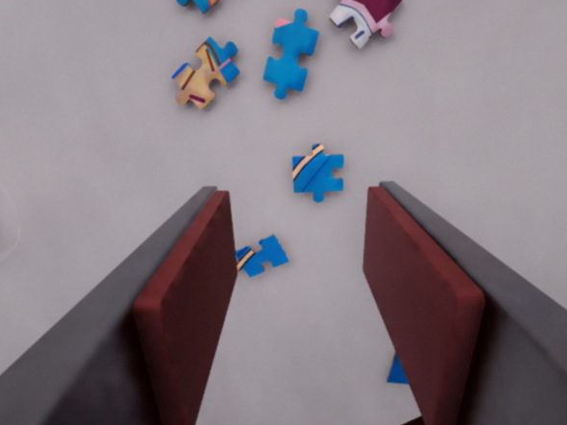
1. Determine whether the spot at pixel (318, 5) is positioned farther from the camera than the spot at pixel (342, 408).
No
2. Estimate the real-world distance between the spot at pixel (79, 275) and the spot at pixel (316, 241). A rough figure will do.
Somewhere around 4 inches.
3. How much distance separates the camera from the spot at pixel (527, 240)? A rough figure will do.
I'd estimate 5 inches.
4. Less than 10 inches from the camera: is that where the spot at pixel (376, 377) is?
Yes
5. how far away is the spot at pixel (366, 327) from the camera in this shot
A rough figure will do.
Estimated at 6 inches.
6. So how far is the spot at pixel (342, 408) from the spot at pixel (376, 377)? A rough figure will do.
About 1 inch.
